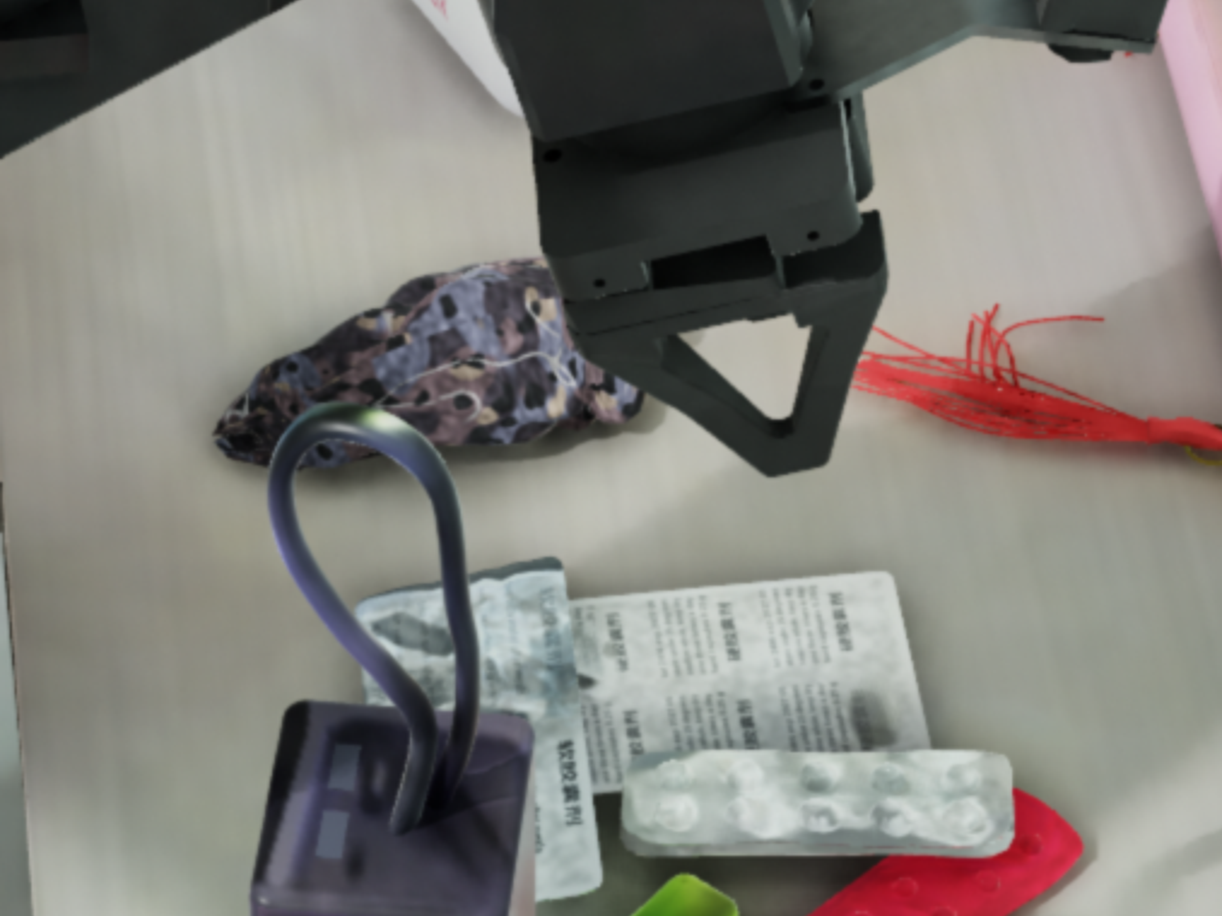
Question: What size is the white blister pack seen at [813, 806] along its longest edge in feet? Answer in JSON.
Answer: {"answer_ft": 0.3}

Question: Tell me the distance between the camera and the red tassel seen at [1124, 427]. [feet] Answer in JSON.
Answer: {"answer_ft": 4.8}

Question: Work out how far the white blister pack seen at [813, 806] is from the camera's viewpoint. [feet] Answer in JSON.
Answer: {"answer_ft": 4.4}

